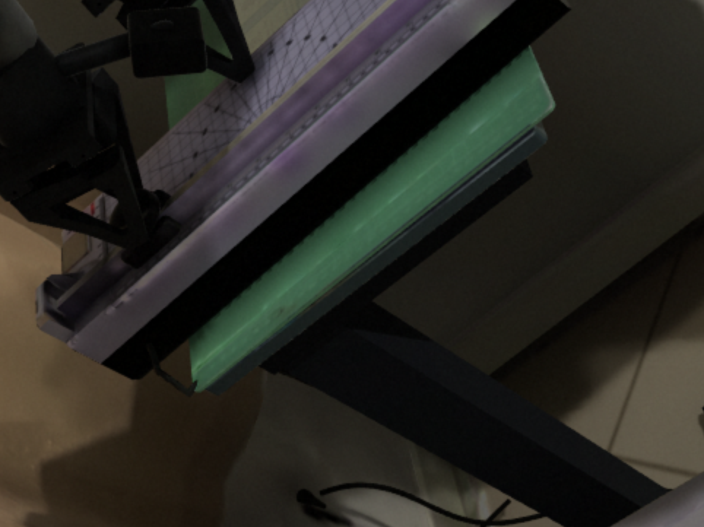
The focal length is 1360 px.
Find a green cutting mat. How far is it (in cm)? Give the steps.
Location: (399, 208)
Endpoints: (192, 376), (543, 76)
Size in pixels = √((543 - 192)² + (376 - 76)²) = 462 px
Physical size ≈ 30.4 cm
Depth = focal length × physical size / size in pixels = 1360 × 30.4 / 462 = 89.5 cm
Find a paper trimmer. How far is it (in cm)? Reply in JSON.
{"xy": [396, 69], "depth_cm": 80.2}
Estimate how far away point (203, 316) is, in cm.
89.6
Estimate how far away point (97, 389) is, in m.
1.380
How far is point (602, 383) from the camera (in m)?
1.952
